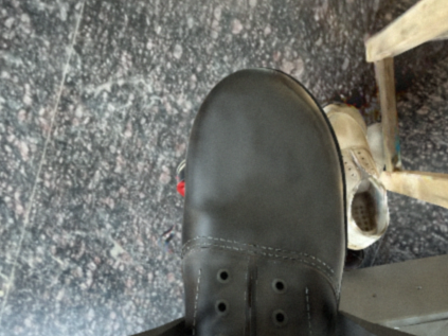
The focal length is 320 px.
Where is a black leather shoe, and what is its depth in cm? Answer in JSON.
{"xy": [257, 305], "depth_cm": 14.4}
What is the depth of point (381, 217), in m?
0.519
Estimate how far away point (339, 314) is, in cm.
16.3
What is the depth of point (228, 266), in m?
0.150
